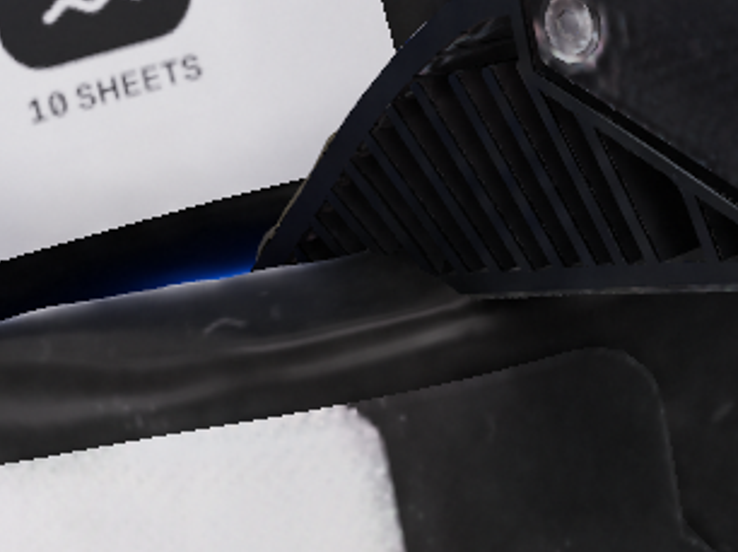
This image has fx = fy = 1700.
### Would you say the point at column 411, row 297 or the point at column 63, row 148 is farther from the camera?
The point at column 63, row 148

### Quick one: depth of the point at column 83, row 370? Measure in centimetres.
14.0cm

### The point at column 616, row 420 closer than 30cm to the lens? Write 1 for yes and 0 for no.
1

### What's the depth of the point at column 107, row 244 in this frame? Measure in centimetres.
19.2cm

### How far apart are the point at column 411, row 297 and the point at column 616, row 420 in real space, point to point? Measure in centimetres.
2.1cm

